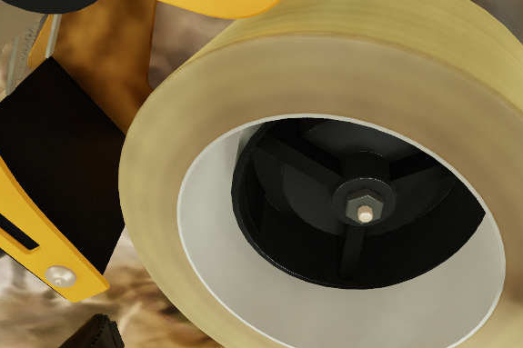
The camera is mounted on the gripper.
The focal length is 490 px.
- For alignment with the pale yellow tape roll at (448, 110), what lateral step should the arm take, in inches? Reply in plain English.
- Relative to the jaws, the side-to-side position of the pale yellow tape roll is 0.8 in right.
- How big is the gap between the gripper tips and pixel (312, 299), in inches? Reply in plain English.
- From the end effector fingertips to pixel (312, 299) it is 2.1 in.
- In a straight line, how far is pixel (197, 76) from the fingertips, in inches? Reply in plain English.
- Pixel (197, 76) is located 2.2 in from the end effector's fingertips.
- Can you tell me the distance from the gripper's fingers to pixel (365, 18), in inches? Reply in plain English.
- The gap from the gripper tips to pixel (365, 18) is around 2.4 in.
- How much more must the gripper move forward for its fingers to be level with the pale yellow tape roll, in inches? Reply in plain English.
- Along the tool axis, the pale yellow tape roll sits beyond the tool tip by 0.5 in.
